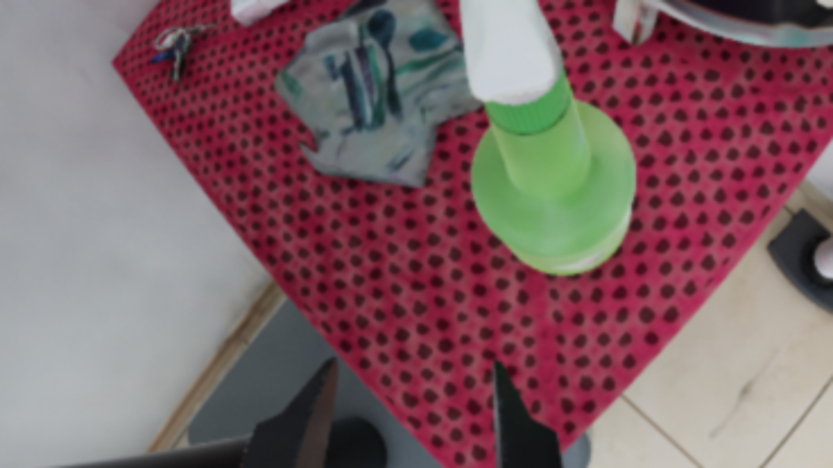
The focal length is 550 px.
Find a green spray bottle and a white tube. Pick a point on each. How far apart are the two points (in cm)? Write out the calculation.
Green spray bottle: at (557, 222), depth ≈ 25.0 cm
White tube: at (829, 265), depth ≈ 82.9 cm
Difference across the image ≈ 60.2 cm
Depth difference = 82.9 − 25.0 = 57.9 cm
Straight-line distance = √(difference across the image² + depth difference²) = √(60.2² + 57.9²) = 83.5 cm
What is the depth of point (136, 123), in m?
0.626
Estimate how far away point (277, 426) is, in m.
0.121
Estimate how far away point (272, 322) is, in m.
0.935
